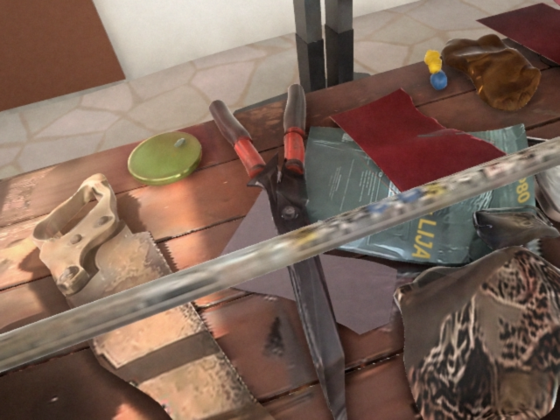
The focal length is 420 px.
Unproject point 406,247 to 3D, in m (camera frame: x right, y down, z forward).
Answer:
(0.135, 0.040, 0.448)

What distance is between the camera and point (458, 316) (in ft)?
1.181

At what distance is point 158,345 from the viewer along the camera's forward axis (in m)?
0.401

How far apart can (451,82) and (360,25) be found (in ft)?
6.561

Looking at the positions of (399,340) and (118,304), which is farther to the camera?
(399,340)

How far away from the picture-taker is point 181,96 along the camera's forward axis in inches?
86.21

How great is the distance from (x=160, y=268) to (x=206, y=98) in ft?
5.932

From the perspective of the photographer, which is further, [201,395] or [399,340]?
[399,340]

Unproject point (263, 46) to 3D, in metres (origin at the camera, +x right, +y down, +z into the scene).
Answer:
(-0.093, -0.935, 2.409)

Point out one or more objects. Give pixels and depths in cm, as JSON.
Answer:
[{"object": "garden shears", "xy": [282, 208], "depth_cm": 46.4}]

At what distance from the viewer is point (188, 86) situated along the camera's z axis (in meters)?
2.245

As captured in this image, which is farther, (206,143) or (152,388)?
(206,143)

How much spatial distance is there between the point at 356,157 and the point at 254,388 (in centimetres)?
31.4

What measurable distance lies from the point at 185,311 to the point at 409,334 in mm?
215

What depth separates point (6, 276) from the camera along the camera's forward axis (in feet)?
1.648

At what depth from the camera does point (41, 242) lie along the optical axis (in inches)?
19.29

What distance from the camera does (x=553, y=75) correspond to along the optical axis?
637mm

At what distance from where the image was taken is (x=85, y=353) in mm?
423
